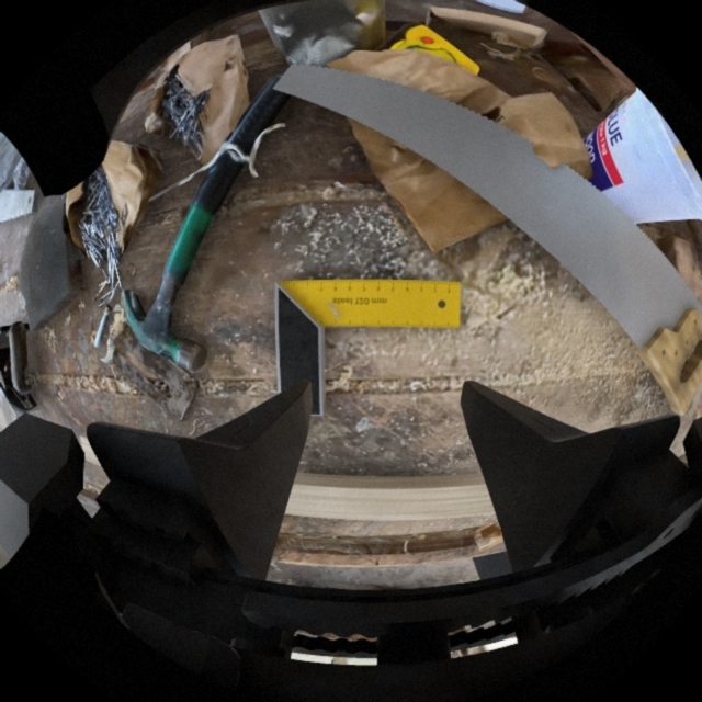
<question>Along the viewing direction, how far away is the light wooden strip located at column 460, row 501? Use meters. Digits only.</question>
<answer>0.206</answer>
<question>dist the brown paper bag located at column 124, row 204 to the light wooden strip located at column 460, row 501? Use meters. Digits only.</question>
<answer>0.381</answer>
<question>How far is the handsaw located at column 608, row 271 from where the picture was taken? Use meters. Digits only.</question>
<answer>0.159</answer>
